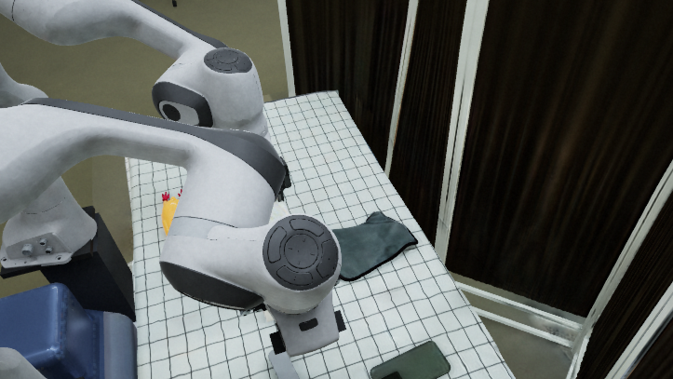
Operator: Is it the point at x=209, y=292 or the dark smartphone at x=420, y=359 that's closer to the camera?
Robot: the point at x=209, y=292
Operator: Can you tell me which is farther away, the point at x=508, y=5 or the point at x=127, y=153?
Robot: the point at x=508, y=5
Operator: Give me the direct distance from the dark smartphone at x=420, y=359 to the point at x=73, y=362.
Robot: approximately 74.0 cm
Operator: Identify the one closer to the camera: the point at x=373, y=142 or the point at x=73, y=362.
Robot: the point at x=73, y=362
